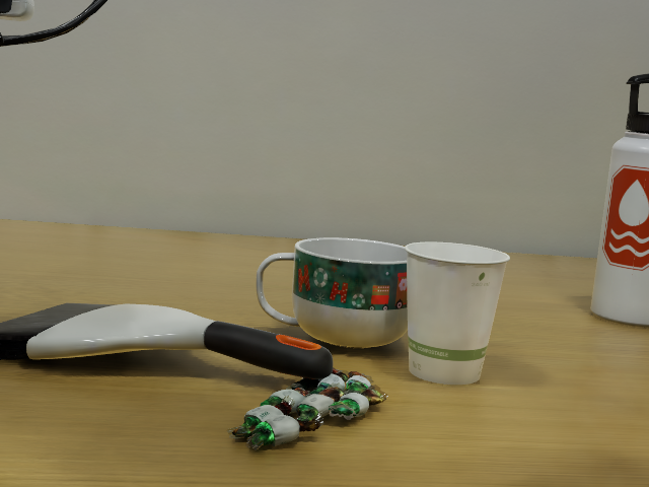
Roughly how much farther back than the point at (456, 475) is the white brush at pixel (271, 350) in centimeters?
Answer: Depth difference is 11.9 cm.
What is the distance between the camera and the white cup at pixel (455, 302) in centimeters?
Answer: It's roughly 72.1 cm from the lens.
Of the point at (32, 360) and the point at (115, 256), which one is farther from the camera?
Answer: The point at (115, 256) is the more distant one.
